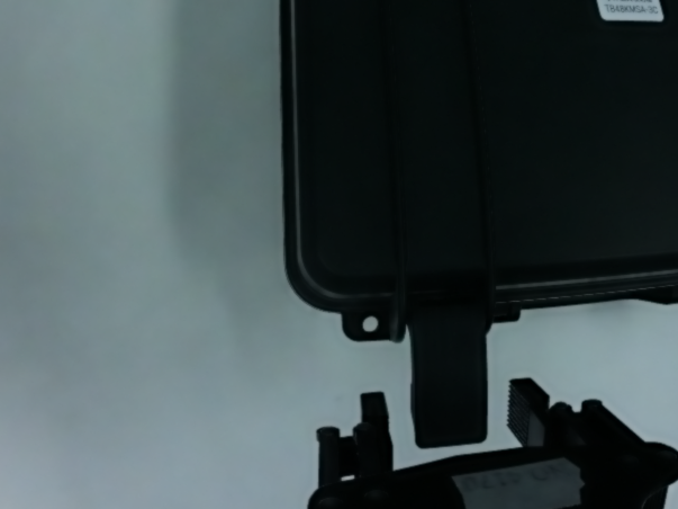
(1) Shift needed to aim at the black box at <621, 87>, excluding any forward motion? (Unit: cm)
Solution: right 6.8, up 11.1
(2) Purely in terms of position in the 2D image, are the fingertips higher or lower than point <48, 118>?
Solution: lower
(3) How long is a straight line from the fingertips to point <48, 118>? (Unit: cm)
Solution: 27.7
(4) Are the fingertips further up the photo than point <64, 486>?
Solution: yes
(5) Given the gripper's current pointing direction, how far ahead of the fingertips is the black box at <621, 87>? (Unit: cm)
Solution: 2.1
